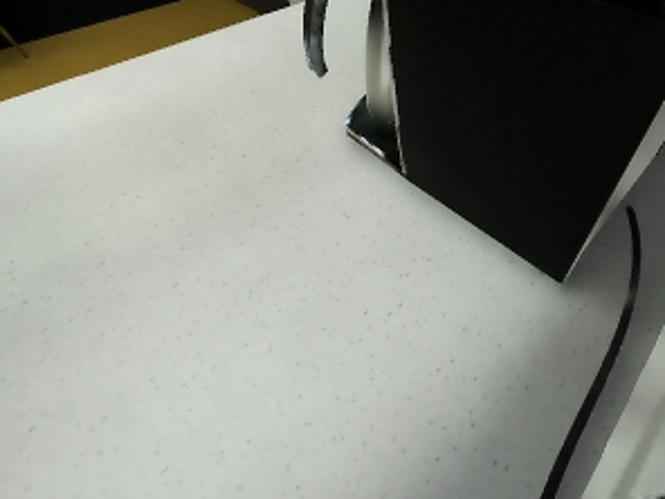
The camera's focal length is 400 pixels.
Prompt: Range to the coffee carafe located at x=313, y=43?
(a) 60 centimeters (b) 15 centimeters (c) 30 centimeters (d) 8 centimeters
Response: c

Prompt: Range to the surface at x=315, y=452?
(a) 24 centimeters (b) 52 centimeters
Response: a

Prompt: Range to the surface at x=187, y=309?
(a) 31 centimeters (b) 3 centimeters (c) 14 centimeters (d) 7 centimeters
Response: a

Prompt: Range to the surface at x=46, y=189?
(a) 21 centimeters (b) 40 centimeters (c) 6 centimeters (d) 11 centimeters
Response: b

